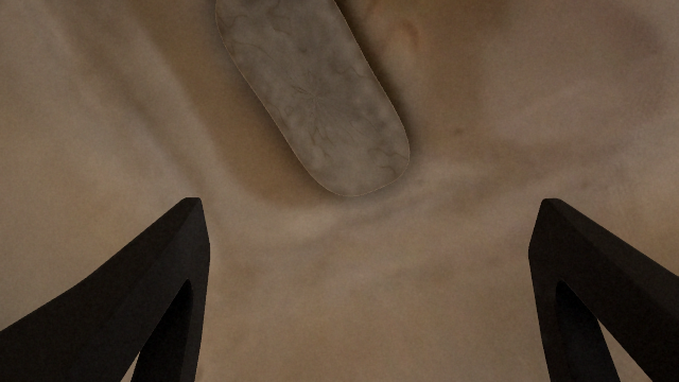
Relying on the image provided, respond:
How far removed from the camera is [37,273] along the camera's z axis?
205 mm

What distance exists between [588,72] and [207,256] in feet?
0.513

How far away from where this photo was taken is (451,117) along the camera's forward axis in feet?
0.738

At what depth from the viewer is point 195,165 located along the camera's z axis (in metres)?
0.244

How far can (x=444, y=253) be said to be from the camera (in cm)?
23.9

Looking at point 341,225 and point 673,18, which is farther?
point 341,225

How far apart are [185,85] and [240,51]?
0.109 ft

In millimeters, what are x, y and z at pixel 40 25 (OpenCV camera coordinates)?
(-102, -56, 207)

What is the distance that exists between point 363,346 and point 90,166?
12.3 cm

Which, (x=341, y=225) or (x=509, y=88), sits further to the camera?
(x=341, y=225)

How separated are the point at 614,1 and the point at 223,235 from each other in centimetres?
17.2

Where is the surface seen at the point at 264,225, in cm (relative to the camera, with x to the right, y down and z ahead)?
(-3.2, 1.5, 25.8)

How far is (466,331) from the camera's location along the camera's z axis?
0.219m

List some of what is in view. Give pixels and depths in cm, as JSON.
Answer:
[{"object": "grey soap bar", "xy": [347, 125], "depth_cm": 21.6}]

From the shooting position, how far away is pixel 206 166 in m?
0.245

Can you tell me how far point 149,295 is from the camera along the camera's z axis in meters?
0.080

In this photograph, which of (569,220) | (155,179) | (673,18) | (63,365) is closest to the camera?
(63,365)

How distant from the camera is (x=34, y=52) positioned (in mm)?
208
